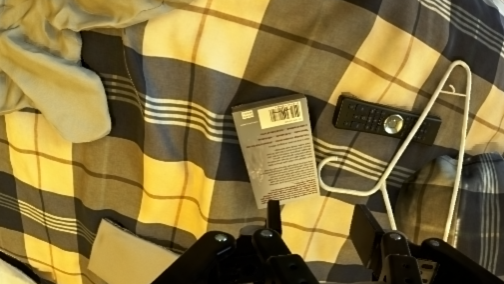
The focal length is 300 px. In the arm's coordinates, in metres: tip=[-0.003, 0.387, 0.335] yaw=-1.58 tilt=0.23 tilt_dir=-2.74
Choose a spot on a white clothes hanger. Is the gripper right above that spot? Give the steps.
White clothes hanger: pixel (382, 183)
Going straight down, the gripper lands at: (273, 89)
Gap right in the picture: about 0.180 m
Gap up in the picture: about -0.122 m
Picture right, in the arm's axes = (cos(yaw), sin(yaw)) = (cos(-1.58), sin(-1.58)) = (-0.009, -1.000)
Picture up, in the arm's axes = (-sin(yaw), cos(yaw)) = (1.000, -0.009)
Move = gap right * picture right + gap up * picture up = 0.180 * (-0.009, -1.000) + (-0.122) * (1.000, -0.009) = (-0.124, -0.179) m
Target = tip + move = (-0.003, 0.387) + (-0.124, -0.179) = (-0.127, 0.208) m
Length of the move = sqrt((-0.124)^2 + (-0.179)^2) = 0.218 m
Lined up (within 0.02 m)? 0.218 >= 0.02, so no
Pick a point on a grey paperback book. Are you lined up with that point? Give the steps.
Grey paperback book: pixel (279, 147)
Going straight down, the gripper lands at: (273, 89)
Gap right in the picture: about 0.014 m
Gap up in the picture: about -0.080 m
Picture right, in the arm's axes = (cos(yaw), sin(yaw)) = (cos(-1.58), sin(-1.58)) = (-0.009, -1.000)
Picture up, in the arm's axes = (-sin(yaw), cos(yaw)) = (1.000, -0.009)
Move = gap right * picture right + gap up * picture up = 0.014 * (-0.009, -1.000) + (-0.080) * (1.000, -0.009) = (-0.080, -0.013) m
Target = tip + move = (-0.003, 0.387) + (-0.080, -0.013) = (-0.083, 0.374) m
Length of the move = sqrt((-0.080)^2 + (-0.013)^2) = 0.081 m
Lined up (within 0.02 m)? 0.081 >= 0.02, so no
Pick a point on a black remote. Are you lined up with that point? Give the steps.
Black remote: pixel (359, 109)
Going straight down, the gripper lands at: (273, 89)
Gap right in the picture: about 0.127 m
Gap up in the picture: about -0.015 m
Picture right, in the arm's axes = (cos(yaw), sin(yaw)) = (cos(-1.58), sin(-1.58)) = (-0.009, -1.000)
Picture up, in the arm's axes = (-sin(yaw), cos(yaw)) = (1.000, -0.009)
Move = gap right * picture right + gap up * picture up = 0.127 * (-0.009, -1.000) + (-0.015) * (1.000, -0.009) = (-0.016, -0.127) m
Target = tip + move = (-0.003, 0.387) + (-0.016, -0.127) = (-0.019, 0.260) m
Length of the move = sqrt((-0.016)^2 + (-0.127)^2) = 0.128 m
Lined up (within 0.02 m)? 0.128 >= 0.02, so no
